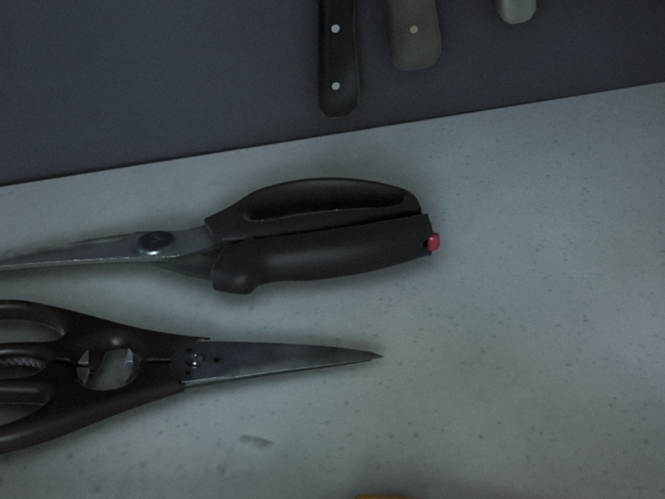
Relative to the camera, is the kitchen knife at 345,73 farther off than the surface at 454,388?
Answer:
yes
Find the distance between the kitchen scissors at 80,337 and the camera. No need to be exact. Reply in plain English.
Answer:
Looks like 0.40 meters.
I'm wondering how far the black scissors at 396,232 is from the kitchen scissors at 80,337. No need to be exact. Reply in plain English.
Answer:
They're about 0.15 meters apart.
